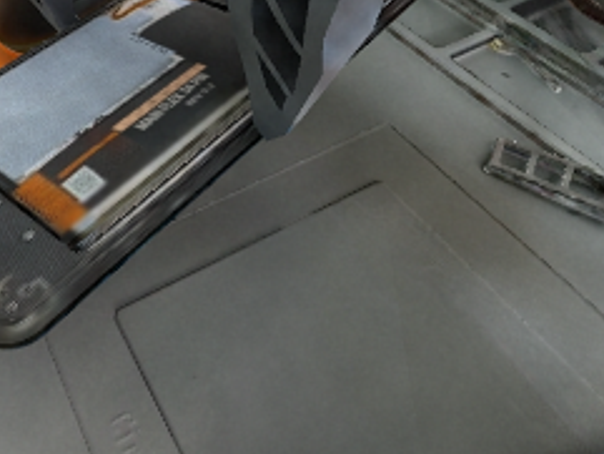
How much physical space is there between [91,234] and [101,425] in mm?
60

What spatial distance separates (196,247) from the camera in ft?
0.631

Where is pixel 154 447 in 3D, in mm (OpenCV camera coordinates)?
(-39, 55, 157)

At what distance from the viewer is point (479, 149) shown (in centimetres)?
22.7

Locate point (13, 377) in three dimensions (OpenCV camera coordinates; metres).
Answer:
(-0.080, 0.041, 0.162)

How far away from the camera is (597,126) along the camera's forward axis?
0.237 metres

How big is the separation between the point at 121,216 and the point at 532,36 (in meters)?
0.193

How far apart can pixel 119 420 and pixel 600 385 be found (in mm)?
123

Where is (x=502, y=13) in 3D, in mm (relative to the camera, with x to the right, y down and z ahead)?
(78, -88, 260)

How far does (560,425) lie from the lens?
0.173m

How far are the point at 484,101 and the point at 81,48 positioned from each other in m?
0.150

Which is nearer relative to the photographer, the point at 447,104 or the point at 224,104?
the point at 224,104

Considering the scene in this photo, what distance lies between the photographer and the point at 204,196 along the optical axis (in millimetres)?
204

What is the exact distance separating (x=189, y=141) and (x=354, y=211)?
0.079 meters

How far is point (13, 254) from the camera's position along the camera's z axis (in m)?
0.116

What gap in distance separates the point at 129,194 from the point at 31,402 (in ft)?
0.229

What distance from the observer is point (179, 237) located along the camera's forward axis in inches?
7.63

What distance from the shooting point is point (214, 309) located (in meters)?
0.180

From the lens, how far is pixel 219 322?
7.01 inches
